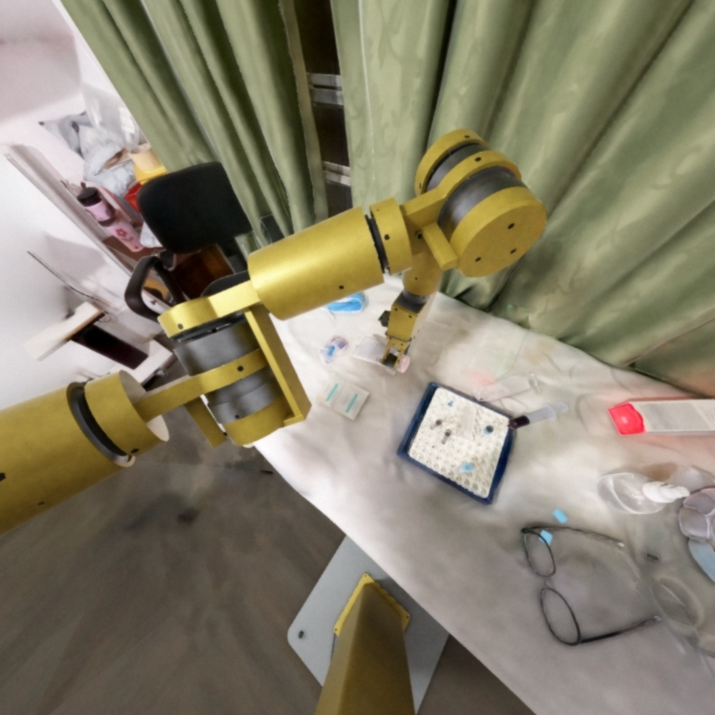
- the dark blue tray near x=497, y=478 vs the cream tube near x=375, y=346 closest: The dark blue tray.
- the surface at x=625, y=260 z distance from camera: 411mm.
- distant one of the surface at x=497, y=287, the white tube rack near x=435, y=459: The surface at x=497, y=287.
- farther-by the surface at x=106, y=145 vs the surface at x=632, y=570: 607mm.
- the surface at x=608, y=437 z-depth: 484mm.
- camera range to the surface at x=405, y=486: 475mm.
